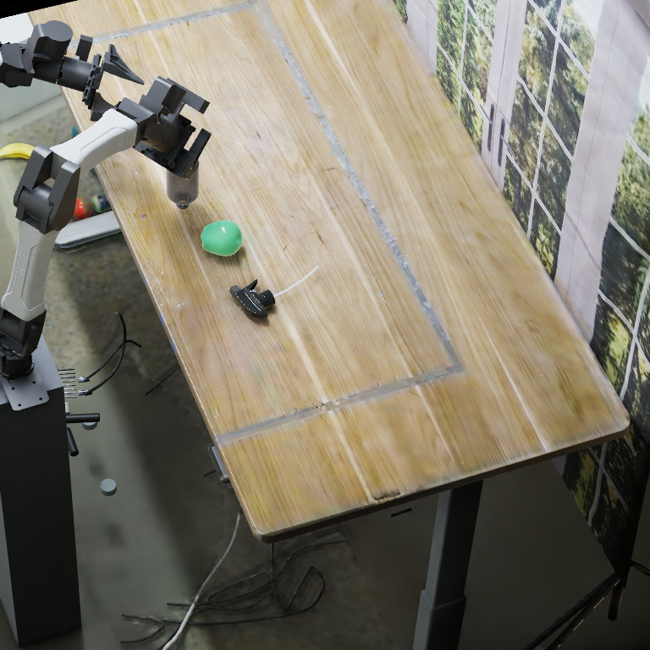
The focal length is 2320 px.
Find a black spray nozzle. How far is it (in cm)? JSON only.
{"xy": [254, 303], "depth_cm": 437.7}
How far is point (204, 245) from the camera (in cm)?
445.2
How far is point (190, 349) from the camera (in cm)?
433.7
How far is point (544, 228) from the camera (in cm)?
447.9
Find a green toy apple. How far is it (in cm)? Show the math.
Location: (219, 238)
Edge pixels: (200, 238), (241, 238)
Apparent span = 241 - 200 = 41 px
Real span ≈ 7.9 cm
Depth = focal length * real span / apparent span = 2320 * 7.9 / 41 = 447.0 cm
